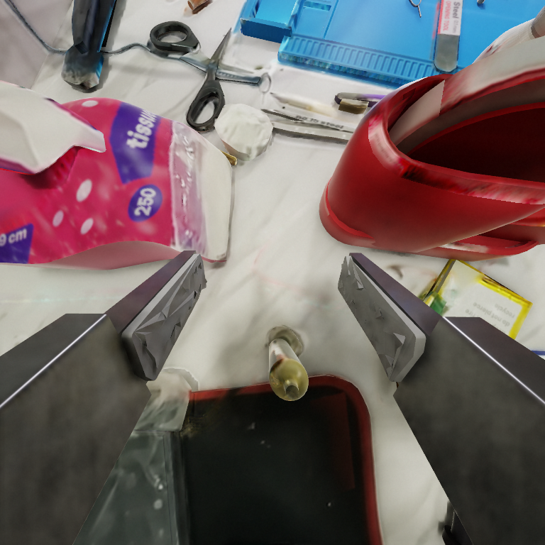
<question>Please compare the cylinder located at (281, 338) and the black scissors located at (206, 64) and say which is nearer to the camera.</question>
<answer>The cylinder.</answer>
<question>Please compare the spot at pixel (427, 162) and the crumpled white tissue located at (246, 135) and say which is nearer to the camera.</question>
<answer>The spot at pixel (427, 162).</answer>
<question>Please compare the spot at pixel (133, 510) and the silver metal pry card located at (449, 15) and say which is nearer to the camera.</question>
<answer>The spot at pixel (133, 510).</answer>
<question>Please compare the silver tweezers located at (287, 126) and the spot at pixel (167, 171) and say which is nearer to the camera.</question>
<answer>The spot at pixel (167, 171).</answer>
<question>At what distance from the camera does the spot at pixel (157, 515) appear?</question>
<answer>Around 13 cm.</answer>
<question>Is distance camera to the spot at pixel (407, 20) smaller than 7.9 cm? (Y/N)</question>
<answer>N.</answer>
